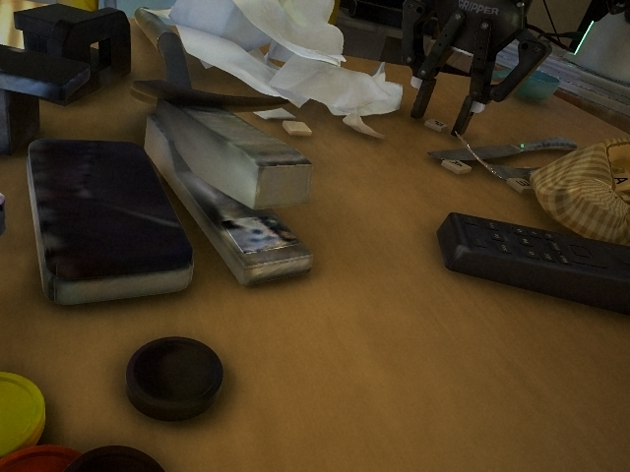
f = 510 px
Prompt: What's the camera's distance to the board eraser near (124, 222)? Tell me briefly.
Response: Looks like 0.215 m.

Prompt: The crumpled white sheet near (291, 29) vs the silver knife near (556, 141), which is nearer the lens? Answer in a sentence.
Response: I'd say the crumpled white sheet.

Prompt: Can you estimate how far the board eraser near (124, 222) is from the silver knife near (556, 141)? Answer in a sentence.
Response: They're about 0.493 m apart.

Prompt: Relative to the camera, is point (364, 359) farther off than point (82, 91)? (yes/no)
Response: no

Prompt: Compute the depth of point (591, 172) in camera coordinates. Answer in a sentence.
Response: Point (591, 172) sits about 0.357 m away.

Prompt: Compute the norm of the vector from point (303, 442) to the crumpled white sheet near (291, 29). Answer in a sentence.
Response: I get 0.326 m.

